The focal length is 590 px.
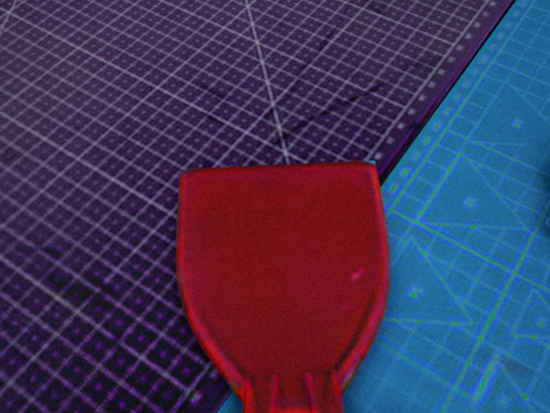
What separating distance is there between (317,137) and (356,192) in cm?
3.4

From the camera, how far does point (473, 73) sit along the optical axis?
26.8 centimetres

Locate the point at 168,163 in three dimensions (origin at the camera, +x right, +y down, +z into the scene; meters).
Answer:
(-0.044, -0.017, 0.241)

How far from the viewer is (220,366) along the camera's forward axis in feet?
0.61

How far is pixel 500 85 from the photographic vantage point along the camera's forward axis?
263 mm

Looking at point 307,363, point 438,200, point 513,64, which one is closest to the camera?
point 307,363

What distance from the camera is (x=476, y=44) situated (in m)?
0.28

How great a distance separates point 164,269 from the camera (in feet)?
0.70

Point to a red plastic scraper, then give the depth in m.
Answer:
(265,328), 0.194 m

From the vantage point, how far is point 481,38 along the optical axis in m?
0.28

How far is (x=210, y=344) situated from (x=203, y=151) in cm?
8.7

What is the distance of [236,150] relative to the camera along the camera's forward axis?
9.63 inches

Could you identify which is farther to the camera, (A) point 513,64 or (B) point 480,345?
(A) point 513,64

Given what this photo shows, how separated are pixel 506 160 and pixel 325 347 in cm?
11.2

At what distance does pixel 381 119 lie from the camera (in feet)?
0.83

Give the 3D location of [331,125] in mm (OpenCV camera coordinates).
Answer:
(24, -35, 251)

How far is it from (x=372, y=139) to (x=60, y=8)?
0.18 m

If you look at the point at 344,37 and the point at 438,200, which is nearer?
the point at 438,200
